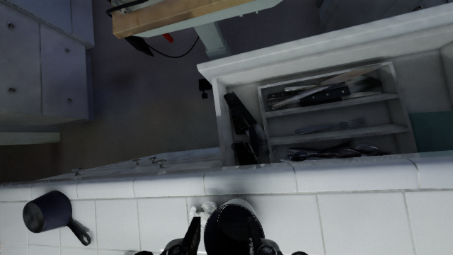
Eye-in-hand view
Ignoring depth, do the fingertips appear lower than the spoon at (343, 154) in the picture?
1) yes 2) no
1) yes
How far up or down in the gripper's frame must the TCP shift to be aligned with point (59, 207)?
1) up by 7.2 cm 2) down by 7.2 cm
2) down by 7.2 cm
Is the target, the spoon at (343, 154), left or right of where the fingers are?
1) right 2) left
1) right
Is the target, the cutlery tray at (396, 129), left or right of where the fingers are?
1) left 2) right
2) right
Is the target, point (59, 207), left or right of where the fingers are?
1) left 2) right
1) left
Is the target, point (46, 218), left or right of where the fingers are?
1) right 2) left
2) left
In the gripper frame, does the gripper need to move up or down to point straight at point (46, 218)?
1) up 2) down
2) down
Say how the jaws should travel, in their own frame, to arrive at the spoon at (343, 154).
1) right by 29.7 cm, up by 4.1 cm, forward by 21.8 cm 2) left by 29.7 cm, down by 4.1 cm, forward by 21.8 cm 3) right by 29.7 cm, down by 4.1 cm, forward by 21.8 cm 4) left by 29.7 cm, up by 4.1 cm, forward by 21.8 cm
1) right by 29.7 cm, up by 4.1 cm, forward by 21.8 cm
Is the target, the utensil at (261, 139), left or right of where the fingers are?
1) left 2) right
2) right
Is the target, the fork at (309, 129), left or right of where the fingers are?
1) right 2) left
1) right
